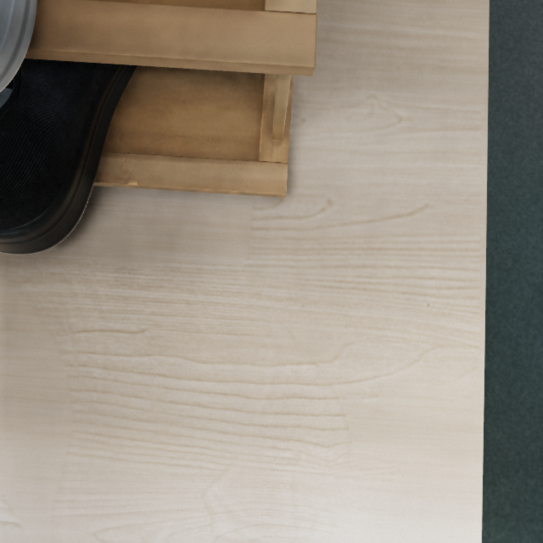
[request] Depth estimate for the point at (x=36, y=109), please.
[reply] 0.332m.
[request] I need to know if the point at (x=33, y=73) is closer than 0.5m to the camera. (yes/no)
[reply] Yes.
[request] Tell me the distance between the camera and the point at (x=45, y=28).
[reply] 0.229m.
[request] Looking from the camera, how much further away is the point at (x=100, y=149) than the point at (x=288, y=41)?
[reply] 0.170m.
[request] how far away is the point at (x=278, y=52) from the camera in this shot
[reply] 0.229m.
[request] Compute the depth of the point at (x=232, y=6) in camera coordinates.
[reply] 0.234m.
